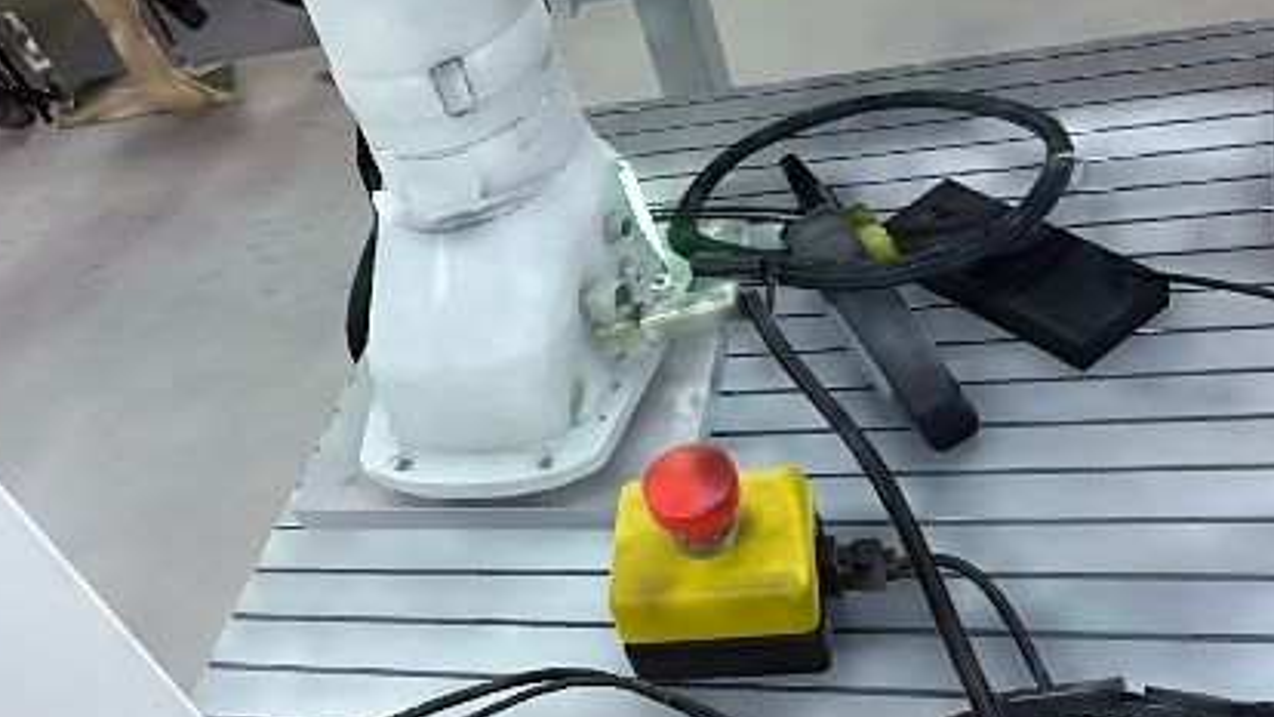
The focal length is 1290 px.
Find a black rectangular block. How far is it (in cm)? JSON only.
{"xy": [1063, 300], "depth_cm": 65.1}
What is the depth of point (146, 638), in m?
1.763
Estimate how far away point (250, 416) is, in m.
2.062
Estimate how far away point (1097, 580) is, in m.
0.549
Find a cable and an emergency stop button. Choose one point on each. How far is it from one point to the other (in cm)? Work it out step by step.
Cable: pixel (533, 675), depth ≈ 49.7 cm
Emergency stop button: pixel (749, 589), depth ≈ 52.0 cm
Difference in the image plane ≈ 9.0 cm
Depth difference = 52.0 − 49.7 = 2.3 cm
Total distance = √(difference in the image plane² + depth difference²) = √(9.0² + 2.3²) = 9.3 cm
